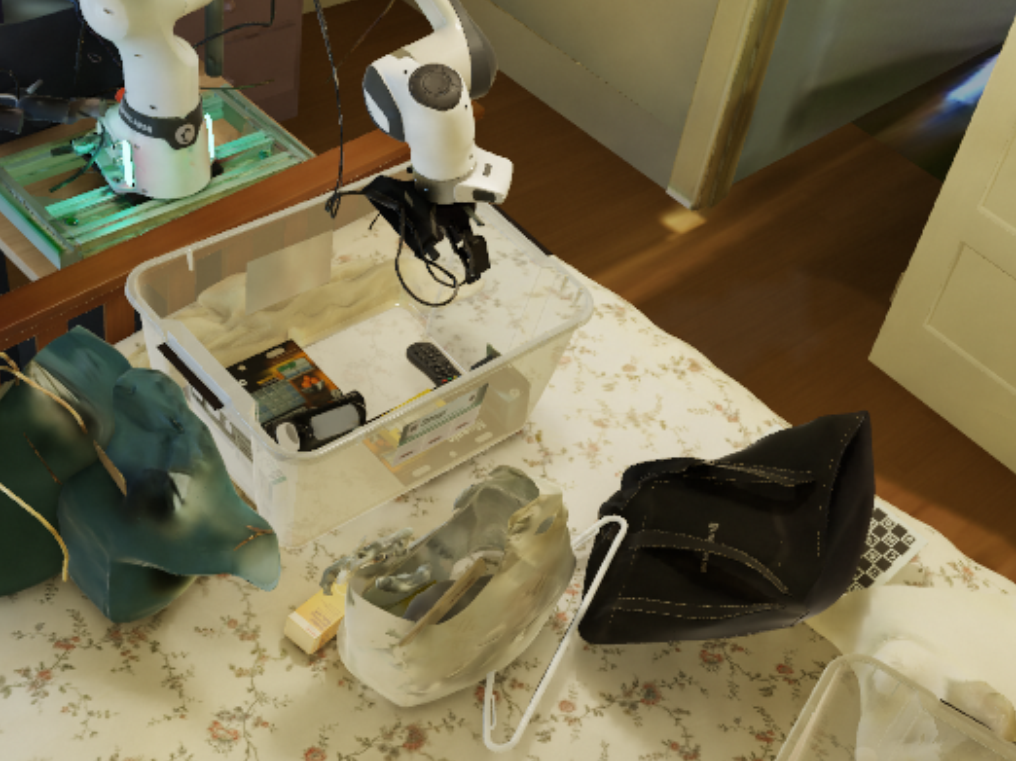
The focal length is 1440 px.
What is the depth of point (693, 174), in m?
3.971
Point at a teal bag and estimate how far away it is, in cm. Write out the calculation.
Position in the image: (82, 442)
Edges: (119, 352), (119, 622)
Apparent span = 622 - 352 = 270 px
True span ~ 33.7 cm
Distance = focal length * true span / apparent span = 1440 * 33.7 / 270 = 179.7 cm
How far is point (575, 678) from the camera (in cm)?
192.0
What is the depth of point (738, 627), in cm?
178.9
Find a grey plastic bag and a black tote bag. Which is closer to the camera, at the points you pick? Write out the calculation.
Grey plastic bag: at (491, 627), depth ~ 176.8 cm
Black tote bag: at (672, 565), depth ~ 195.1 cm
Depths: 176.8 < 195.1
Closer to the camera: grey plastic bag
